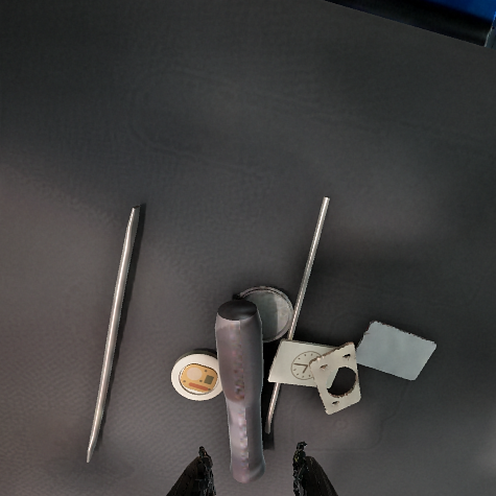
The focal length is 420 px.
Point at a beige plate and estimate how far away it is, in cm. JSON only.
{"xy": [352, 396], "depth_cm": 17.4}
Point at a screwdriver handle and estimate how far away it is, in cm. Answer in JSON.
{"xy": [249, 371], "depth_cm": 14.8}
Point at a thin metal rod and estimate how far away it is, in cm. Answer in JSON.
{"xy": [302, 287], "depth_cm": 15.5}
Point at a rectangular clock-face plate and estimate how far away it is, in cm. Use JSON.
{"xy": [290, 363], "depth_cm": 16.3}
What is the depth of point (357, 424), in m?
0.183
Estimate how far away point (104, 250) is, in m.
0.150
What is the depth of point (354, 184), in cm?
14.6
